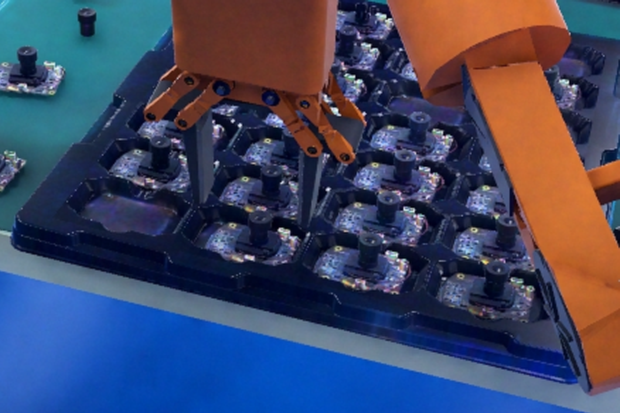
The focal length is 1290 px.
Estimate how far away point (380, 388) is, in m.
1.830
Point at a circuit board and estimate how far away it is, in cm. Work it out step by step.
Position in the image: (36, 77)
Opposite edges: (22, 93), (27, 45)
Apparent size = √((27 − 22)² + (93 − 45)²) = 48 px
Real size ≈ 3.6 cm
Depth = focal length × real size ÷ apparent size = 1290 × 3.6 ÷ 48 = 96.8 cm
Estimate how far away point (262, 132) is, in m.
0.908
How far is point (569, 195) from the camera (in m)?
0.453
